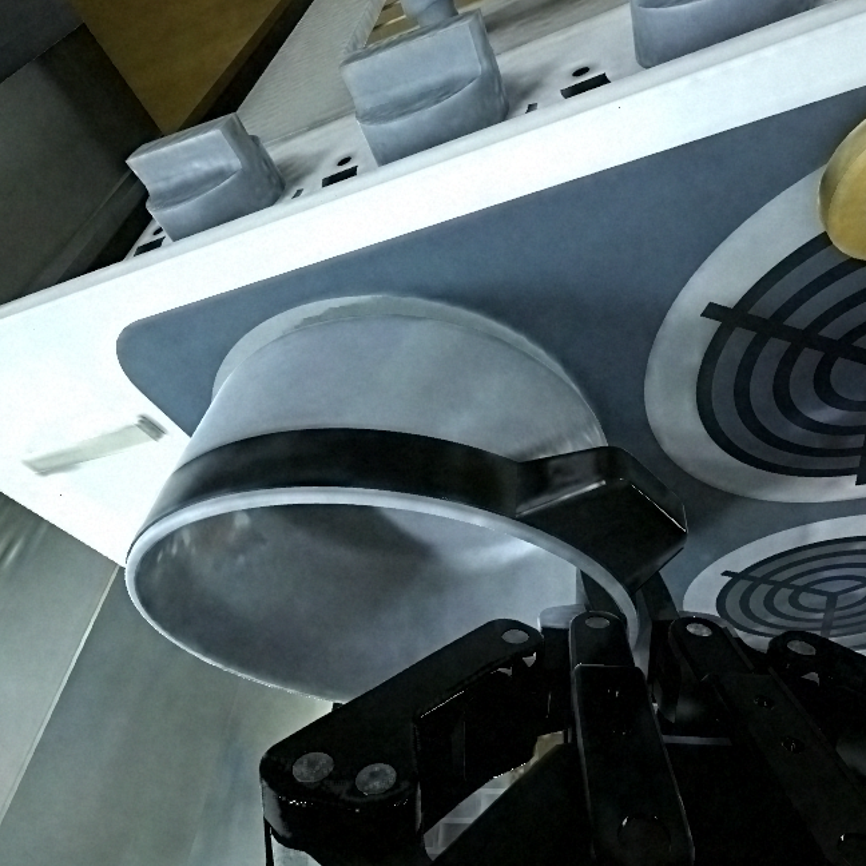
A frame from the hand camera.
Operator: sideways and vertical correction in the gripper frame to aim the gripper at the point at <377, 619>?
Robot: 7.7 centimetres left; 3.1 centimetres down
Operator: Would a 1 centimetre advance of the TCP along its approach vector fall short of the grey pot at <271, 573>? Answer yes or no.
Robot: yes
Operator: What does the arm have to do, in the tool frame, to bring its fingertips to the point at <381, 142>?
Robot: 6.3 centimetres left; 11.6 centimetres up; 1.6 centimetres forward
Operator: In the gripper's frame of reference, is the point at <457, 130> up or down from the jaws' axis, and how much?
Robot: 11.7 centimetres up
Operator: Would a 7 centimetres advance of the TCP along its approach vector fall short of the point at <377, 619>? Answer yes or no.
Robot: no
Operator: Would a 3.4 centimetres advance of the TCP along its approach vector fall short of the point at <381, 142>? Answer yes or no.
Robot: no
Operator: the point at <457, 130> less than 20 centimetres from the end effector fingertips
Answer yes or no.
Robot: yes
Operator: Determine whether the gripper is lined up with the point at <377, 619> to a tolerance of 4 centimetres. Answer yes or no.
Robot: no
